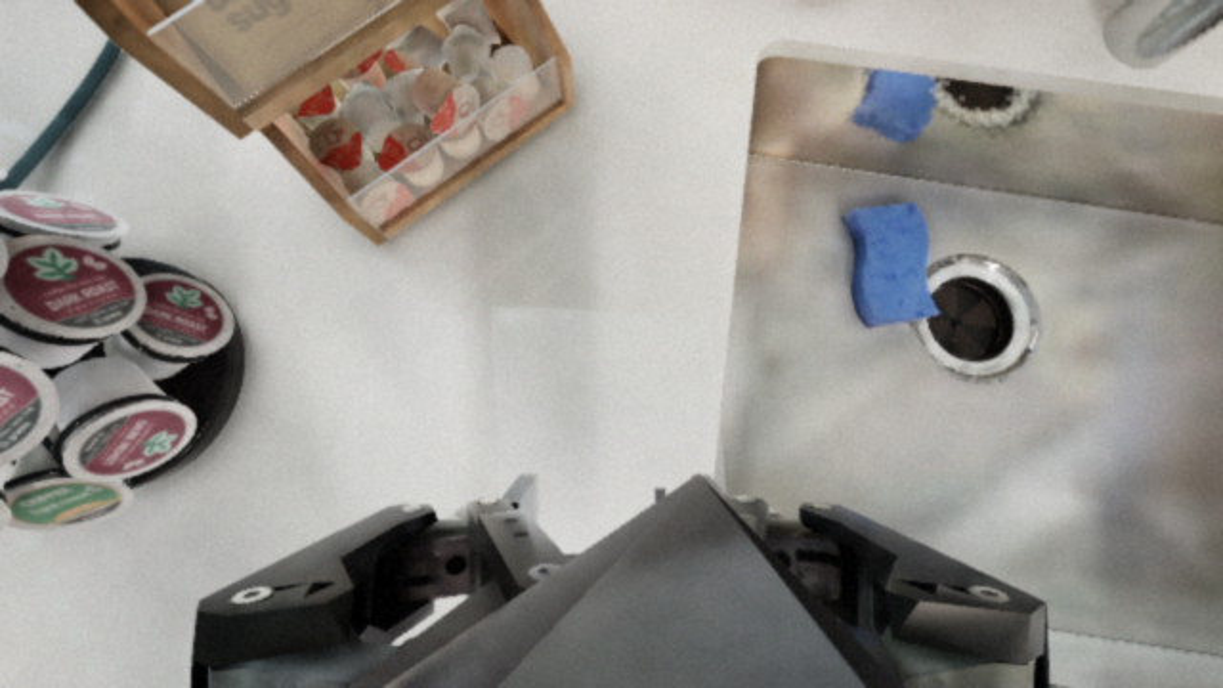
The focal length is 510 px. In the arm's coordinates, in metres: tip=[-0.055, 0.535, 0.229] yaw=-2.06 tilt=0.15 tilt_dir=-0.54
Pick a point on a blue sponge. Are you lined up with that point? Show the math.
Blue sponge: at (883, 289)
Where the gripper would land: (612, 469)
Error right in the image ≈ 0.262 m
Error up in the image ≈ 0.157 m
Image right, in the arm's axes = (cos(yaw), sin(yaw)) = (cos(-2.06), sin(-2.06)) = (-0.470, -0.883)
Image up, in the arm's axes = (-sin(yaw), cos(yaw)) = (0.883, -0.470)
Move = error right × image right + error up × image up = 0.262 × (-0.470, -0.883) + 0.157 × (0.883, -0.470) = (0.015, -0.305) m
Goal = tip + move = (-0.055, 0.535) + (0.015, -0.305) = (-0.040, 0.230) m
Length of the move = √(0.015² + (-0.305)²) = 0.305 m
Lined up (within 0.02 m)? 0.305 ≥ 0.02, so no
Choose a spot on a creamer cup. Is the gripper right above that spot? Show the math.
Creamer cup: at (453, 107)
Where the gripper would land: (612, 469)
Error right in the image ≈ -0.093 m
Error up in the image ≈ 0.210 m
Image right, in the arm's axes = (cos(yaw), sin(yaw)) = (cos(-2.06), sin(-2.06)) = (-0.470, -0.883)
Image up, in the arm's axes = (-sin(yaw), cos(yaw)) = (0.883, -0.470)
Move = error right × image right + error up × image up = -0.093 × (-0.470, -0.883) + 0.210 × (0.883, -0.470) = (0.229, -0.017) m
Goal = tip + move = (-0.055, 0.535) + (0.229, -0.017) = (0.174, 0.518) m
Length of the move = √(0.229² + (-0.017)²) = 0.230 m
Lined up (within 0.02 m)? 0.230 ≥ 0.02, so no
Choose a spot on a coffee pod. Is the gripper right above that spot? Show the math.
Coffee pod: at (65, 297)
Where the gripper would land: (612, 469)
Error right in the image ≈ -0.231 m
Error up in the image ≈ 0.080 m
Image right, in the arm's axes = (cos(yaw), sin(yaw)) = (cos(-2.06), sin(-2.06)) = (-0.470, -0.883)
Image up, in the arm's axes = (-sin(yaw), cos(yaw)) = (0.883, -0.470)
Move = error right × image right + error up × image up = -0.231 × (-0.470, -0.883) + 0.080 × (0.883, -0.470) = (0.179, 0.166) m
Goal = tip + move = (-0.055, 0.535) + (0.179, 0.166) = (0.124, 0.701) m
Length of the move = √(0.179² + 0.166²) = 0.244 m
Lined up (within 0.02 m)? 0.244 ≥ 0.02, so no
